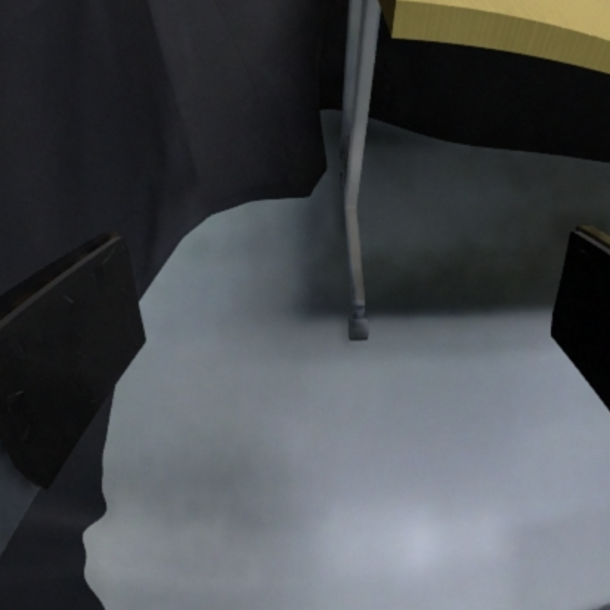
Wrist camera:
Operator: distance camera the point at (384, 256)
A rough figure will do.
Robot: 101 centimetres
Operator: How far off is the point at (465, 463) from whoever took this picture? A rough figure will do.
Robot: 76 centimetres
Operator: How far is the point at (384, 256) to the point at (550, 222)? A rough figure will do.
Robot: 53 centimetres
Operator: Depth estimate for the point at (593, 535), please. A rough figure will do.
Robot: 65 centimetres
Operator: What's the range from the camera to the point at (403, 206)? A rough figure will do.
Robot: 109 centimetres
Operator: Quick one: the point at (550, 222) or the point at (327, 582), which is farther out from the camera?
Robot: the point at (550, 222)
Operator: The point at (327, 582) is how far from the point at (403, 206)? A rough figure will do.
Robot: 92 centimetres
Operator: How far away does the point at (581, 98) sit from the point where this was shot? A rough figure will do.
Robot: 99 centimetres
